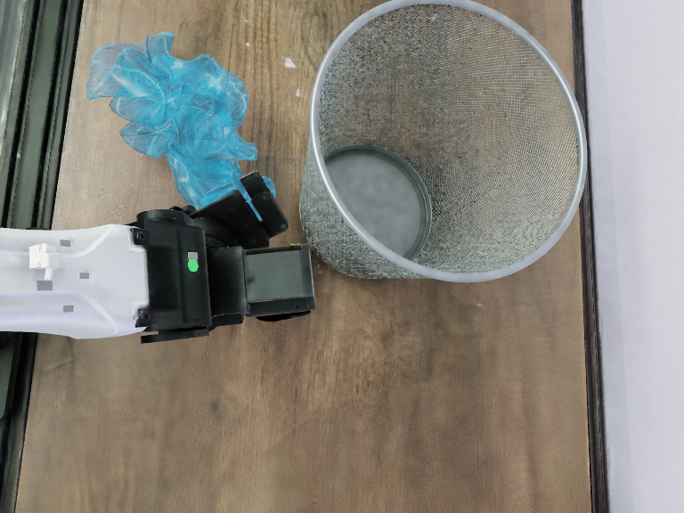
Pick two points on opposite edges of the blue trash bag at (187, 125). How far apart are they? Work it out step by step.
Actual size ~ 12.9 cm
Opposite edges: (155, 158), (236, 76)
Apparent size = sqrt((236 - 155)**2 + (158 - 76)**2) = 115 px
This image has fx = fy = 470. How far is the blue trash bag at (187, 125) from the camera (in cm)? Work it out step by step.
Distance = focal length * actual size / apparent size = 470 * 12.9 / 115 = 52.7 cm
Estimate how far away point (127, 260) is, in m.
0.266
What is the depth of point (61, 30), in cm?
58.0
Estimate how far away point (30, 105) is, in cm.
55.2
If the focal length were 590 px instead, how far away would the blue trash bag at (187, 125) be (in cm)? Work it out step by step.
Distance = focal length * actual size / apparent size = 590 * 12.9 / 115 = 66.2 cm
